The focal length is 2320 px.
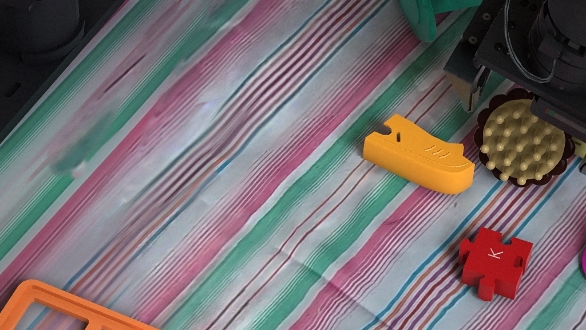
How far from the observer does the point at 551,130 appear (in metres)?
1.497

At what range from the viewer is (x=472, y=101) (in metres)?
1.482

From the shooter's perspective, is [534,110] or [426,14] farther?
[426,14]

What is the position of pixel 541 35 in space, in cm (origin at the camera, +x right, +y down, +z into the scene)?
(15.0, -7.8, 139.5)

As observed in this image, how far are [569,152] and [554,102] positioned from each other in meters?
0.106

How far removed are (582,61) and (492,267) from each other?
16.5 cm

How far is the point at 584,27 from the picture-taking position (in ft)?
4.440

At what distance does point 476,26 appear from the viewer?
1456mm

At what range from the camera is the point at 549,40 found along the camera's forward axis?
1380 mm

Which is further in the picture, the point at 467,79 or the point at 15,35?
the point at 15,35

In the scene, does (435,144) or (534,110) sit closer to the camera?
(534,110)

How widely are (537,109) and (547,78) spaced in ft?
0.161

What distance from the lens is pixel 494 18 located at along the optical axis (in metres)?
1.461

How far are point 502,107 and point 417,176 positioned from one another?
0.072 meters

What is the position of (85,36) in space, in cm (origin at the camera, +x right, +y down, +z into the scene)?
(-14.3, -8.8, 159.3)

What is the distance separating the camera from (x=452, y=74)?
4.751ft

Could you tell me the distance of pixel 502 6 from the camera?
1.446m
